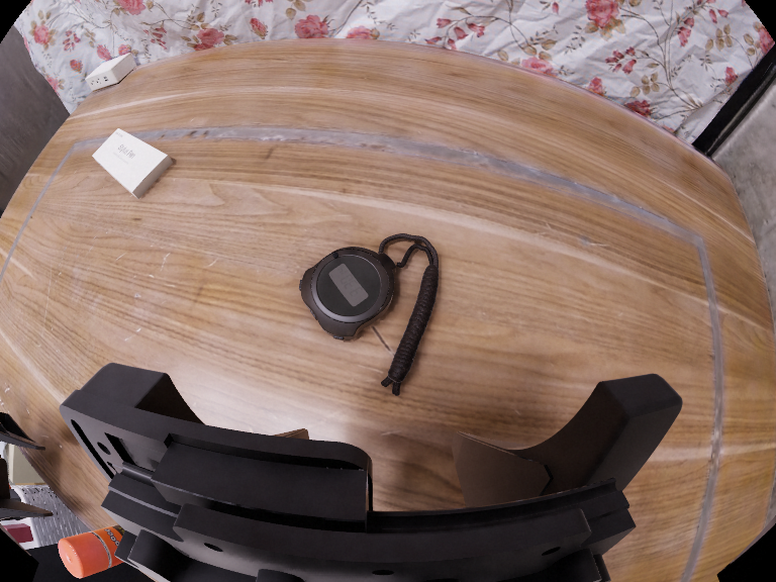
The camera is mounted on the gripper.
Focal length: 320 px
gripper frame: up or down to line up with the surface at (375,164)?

up

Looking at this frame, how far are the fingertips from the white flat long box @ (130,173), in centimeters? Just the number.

39.8

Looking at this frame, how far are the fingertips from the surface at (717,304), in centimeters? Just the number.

42.3

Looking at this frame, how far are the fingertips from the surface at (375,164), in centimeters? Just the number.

24.2

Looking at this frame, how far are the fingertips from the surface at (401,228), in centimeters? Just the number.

17.0

